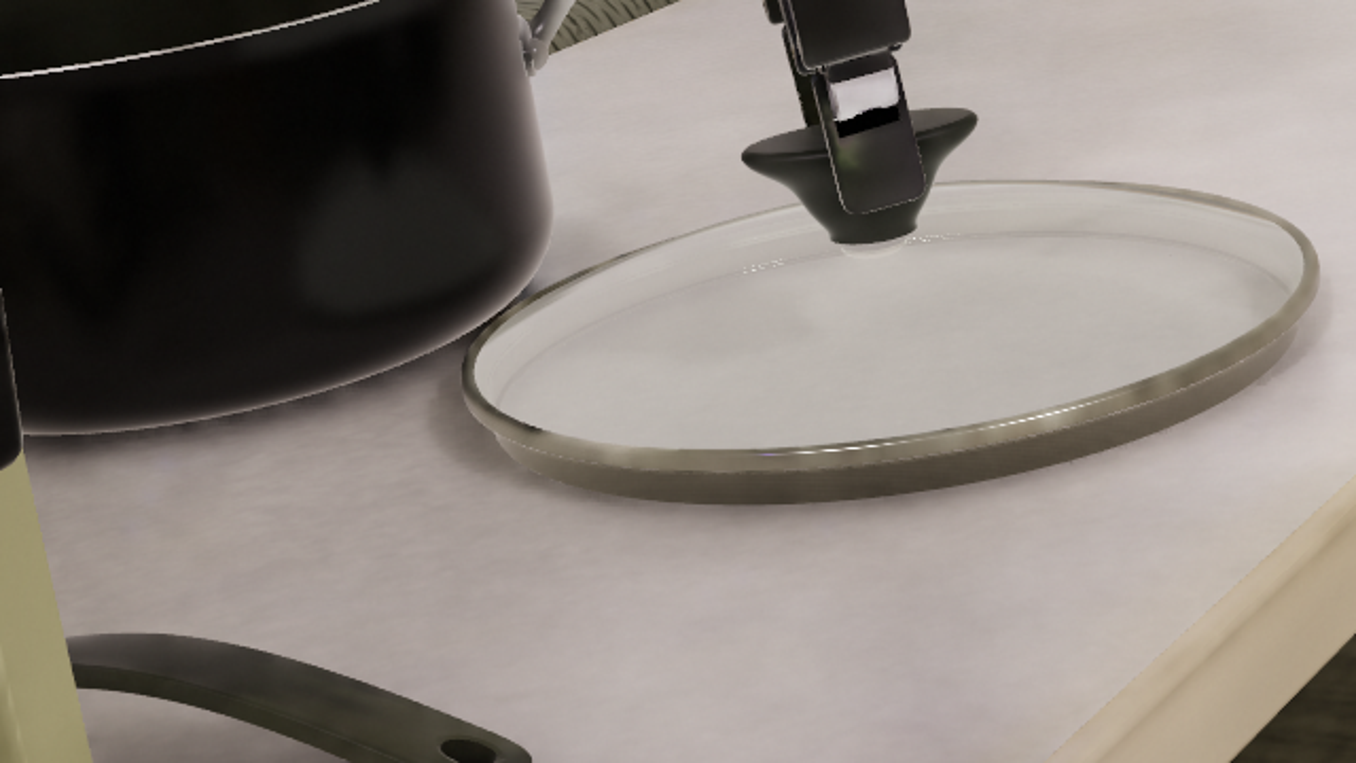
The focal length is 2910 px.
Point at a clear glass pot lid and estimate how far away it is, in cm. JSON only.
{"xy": [984, 278], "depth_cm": 74.4}
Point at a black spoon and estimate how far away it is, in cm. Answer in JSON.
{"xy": [333, 708], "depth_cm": 57.7}
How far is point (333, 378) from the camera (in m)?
0.84
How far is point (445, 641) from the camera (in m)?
0.66
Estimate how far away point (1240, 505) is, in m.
0.66
